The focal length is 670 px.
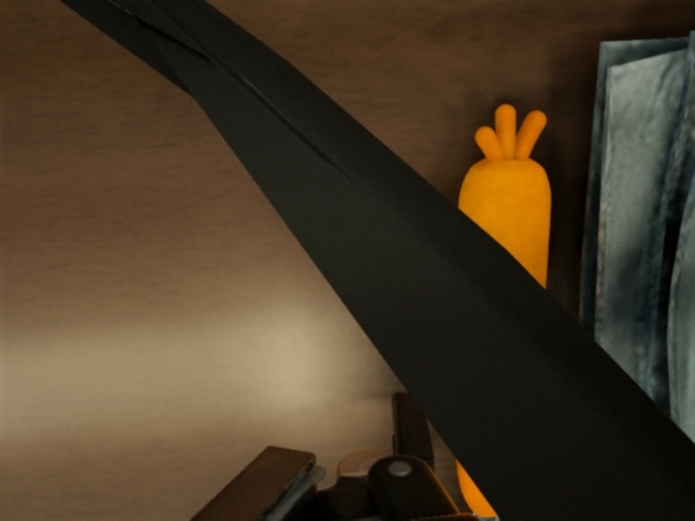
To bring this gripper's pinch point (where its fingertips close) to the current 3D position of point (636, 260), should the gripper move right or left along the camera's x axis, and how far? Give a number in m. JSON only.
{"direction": "right", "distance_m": 0.031}

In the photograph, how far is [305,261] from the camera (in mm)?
161

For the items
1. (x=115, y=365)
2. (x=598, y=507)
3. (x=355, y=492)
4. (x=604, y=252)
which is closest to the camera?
(x=598, y=507)

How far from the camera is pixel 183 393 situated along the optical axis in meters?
0.168

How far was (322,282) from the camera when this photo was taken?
16.3 cm

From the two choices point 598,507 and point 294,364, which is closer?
point 598,507

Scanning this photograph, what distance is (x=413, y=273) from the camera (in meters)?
0.031

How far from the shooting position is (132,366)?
166mm

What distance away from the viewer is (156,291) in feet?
0.531

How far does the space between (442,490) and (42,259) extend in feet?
0.354

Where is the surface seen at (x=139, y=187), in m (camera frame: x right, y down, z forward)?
(-0.049, -0.017, 0.156)

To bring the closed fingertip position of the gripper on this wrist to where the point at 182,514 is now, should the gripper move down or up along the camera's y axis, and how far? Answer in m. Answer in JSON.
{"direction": "down", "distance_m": 0.025}

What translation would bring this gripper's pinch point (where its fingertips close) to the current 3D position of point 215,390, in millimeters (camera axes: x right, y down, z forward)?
(-66, -9, 0)

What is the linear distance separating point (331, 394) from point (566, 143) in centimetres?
8.4

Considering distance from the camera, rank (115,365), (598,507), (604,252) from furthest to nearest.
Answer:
(115,365) > (604,252) > (598,507)

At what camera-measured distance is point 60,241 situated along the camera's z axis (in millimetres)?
158

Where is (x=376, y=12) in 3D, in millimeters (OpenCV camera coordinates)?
(6, -56, 149)

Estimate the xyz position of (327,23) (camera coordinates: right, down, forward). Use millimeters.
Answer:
(-5, -53, 149)

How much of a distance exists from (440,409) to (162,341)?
0.145m

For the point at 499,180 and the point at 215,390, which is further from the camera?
the point at 215,390

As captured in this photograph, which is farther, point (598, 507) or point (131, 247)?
point (131, 247)

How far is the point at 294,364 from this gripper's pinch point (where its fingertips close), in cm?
4.8

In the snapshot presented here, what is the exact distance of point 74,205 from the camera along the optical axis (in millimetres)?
157

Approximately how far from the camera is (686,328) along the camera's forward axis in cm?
13.9

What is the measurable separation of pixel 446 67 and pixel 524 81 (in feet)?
0.060

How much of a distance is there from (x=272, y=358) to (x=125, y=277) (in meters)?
0.041

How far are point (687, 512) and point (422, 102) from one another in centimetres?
13.5
